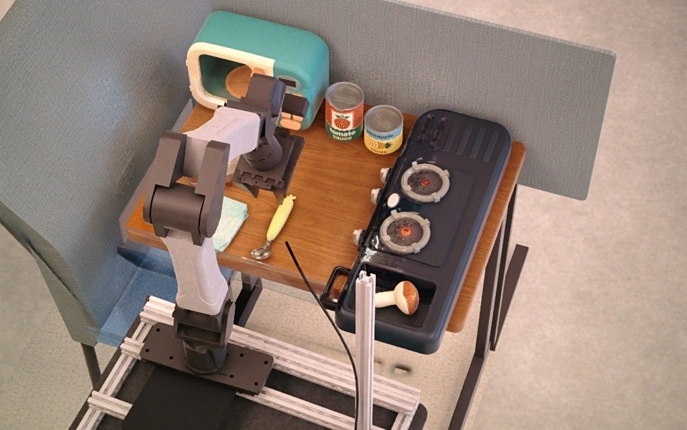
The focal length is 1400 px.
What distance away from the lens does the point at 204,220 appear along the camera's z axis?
181.7cm

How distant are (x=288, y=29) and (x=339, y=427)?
0.709 meters

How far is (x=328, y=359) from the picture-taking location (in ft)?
7.098

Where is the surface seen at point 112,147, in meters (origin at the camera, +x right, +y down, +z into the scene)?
(-0.400, -0.117, 2.421)

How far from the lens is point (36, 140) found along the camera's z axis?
234.4 centimetres

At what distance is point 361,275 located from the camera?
70.79 inches

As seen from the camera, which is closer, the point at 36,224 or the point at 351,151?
the point at 36,224

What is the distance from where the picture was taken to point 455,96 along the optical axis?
2421 millimetres

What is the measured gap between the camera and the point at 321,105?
2500 mm

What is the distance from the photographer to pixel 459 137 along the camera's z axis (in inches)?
94.18

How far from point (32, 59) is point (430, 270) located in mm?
775

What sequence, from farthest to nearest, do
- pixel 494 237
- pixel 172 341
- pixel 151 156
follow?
1. pixel 151 156
2. pixel 494 237
3. pixel 172 341

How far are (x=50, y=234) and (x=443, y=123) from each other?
2.258 feet

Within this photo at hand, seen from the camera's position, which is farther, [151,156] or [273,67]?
[151,156]

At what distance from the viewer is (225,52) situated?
2.366 m

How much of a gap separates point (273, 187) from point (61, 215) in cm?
37.4

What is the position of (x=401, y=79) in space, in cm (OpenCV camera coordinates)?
(10.1, -23.5, 243.5)

